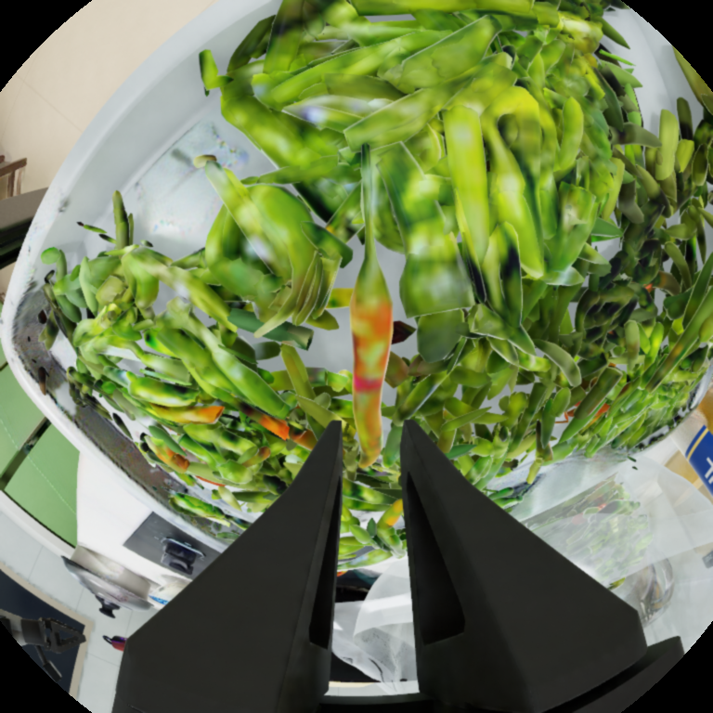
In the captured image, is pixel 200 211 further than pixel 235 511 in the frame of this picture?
No

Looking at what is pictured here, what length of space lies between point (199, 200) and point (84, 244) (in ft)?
0.208

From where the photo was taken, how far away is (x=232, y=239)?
0.249ft

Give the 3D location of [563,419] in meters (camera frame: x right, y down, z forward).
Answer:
(0.119, 0.036, 0.145)

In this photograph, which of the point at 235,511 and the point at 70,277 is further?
the point at 235,511

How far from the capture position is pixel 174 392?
0.105 m

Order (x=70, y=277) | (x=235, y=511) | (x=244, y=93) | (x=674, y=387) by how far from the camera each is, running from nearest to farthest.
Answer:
(x=244, y=93)
(x=70, y=277)
(x=674, y=387)
(x=235, y=511)

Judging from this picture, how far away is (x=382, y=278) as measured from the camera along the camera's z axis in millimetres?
72

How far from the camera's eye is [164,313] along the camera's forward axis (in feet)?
0.290

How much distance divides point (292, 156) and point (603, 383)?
0.464ft

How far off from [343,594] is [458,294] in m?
0.384

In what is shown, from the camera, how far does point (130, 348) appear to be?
0.318ft

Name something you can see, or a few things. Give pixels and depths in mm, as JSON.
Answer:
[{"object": "long chili", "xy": [363, 330], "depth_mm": 77}]

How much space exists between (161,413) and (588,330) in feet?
0.594

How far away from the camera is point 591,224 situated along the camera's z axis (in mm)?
61

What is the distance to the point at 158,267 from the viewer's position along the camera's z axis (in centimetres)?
8.1

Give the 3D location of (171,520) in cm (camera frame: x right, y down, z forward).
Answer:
(-13.0, 11.5, 16.6)

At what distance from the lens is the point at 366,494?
13.3cm
